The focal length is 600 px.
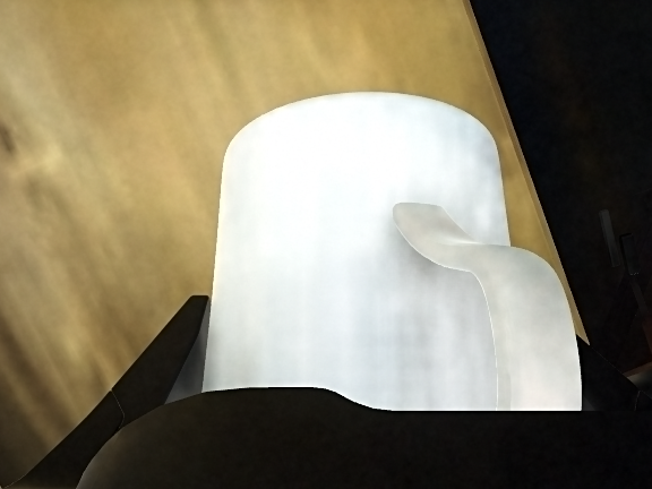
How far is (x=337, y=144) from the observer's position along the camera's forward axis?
0.11m

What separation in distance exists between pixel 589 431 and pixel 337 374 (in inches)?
2.89

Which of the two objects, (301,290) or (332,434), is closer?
(332,434)

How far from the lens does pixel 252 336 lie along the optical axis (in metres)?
0.11

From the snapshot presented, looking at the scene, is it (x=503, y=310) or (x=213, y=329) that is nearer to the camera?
(x=503, y=310)

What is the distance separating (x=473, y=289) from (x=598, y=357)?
0.03m

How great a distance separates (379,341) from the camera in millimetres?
99

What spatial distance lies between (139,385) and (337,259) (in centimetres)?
4.3

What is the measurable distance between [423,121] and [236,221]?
0.04 metres

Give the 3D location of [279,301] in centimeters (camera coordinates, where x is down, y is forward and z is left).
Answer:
(1.0, 10.6, 0.8)

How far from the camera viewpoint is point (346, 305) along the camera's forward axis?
0.10 metres

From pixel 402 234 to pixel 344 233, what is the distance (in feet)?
0.03

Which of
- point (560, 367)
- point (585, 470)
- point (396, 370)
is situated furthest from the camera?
point (396, 370)

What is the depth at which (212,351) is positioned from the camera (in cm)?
11.8

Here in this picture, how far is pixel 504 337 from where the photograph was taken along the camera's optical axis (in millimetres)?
72

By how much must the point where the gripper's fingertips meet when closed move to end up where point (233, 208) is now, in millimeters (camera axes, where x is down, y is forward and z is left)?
(-23, -19, 25)

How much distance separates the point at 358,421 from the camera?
0.088 feet

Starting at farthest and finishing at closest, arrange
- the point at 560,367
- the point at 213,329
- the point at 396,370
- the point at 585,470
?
the point at 213,329 > the point at 396,370 > the point at 560,367 > the point at 585,470

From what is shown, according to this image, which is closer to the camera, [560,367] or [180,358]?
[560,367]

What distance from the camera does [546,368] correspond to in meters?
0.07

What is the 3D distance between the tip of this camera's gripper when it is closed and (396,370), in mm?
45

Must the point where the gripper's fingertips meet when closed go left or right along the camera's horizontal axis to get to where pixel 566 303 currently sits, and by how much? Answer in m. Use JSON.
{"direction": "right", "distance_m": 0.023}

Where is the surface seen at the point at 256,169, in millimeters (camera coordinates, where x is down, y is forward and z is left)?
(-15, 119, 14)

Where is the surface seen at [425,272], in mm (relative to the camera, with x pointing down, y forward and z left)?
(5, 105, -17)

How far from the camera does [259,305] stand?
0.11m

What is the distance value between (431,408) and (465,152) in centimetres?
5.0
